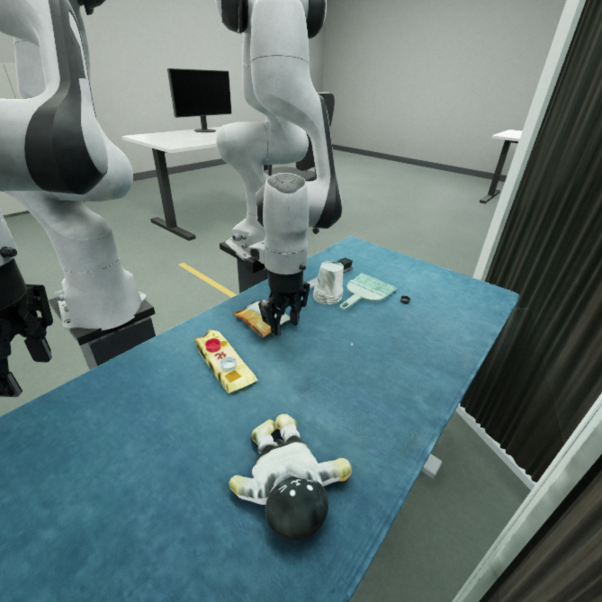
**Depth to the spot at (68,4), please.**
About 42.0 cm.

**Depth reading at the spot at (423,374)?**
About 71.9 cm.

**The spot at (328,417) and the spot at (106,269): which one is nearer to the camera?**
The spot at (328,417).

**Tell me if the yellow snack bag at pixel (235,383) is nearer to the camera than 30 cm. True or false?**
False.

